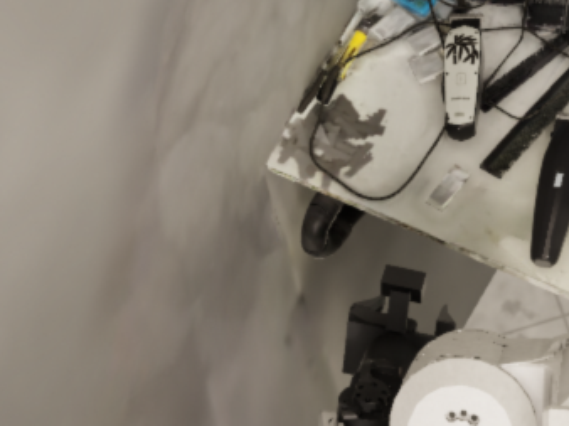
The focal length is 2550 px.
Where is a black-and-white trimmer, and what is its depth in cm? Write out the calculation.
Position in the image: (457, 41)
Edge pixels: (444, 76), (483, 76)
Size in the image = 483 - 444 = 39 px
Actual size ≈ 4.4 cm
Distance from the camera = focal length × actual size / size in the image = 2550 × 4.4 / 39 = 287.7 cm
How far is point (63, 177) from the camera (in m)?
2.419
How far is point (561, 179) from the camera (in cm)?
278.4
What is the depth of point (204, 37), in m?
2.595
